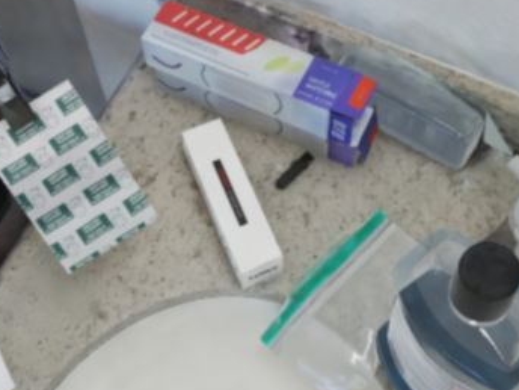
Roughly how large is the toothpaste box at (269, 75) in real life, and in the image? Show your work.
Real size ≈ 22.6 cm
Endpoints: (150, 24), (369, 119)
Size in the image = √((369 − 150)² + (119 − 24)²) = 239 px
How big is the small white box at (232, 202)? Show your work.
Real size ≈ 16.0 cm
Endpoints: (199, 125), (265, 279)
Size in the image = √((265 − 199)² + (279 − 125)²) = 168 px
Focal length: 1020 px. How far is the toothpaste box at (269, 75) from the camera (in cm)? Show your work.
Distance = focal length × real size / size in the image = 1020 × 22.6 / 239 = 96.5 cm
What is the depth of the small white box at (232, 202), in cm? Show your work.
Distance = focal length × real size / size in the image = 1020 × 16.0 / 168 = 97.1 cm
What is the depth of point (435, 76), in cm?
95.3
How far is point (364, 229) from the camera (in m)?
0.957
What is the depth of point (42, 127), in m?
0.793
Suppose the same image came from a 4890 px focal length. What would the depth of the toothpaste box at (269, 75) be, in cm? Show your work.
Distance = focal length × real size / size in the image = 4890 × 22.6 / 239 = 462.4 cm
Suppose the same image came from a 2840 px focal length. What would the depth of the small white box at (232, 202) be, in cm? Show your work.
Distance = focal length × real size / size in the image = 2840 × 16.0 / 168 = 270.5 cm
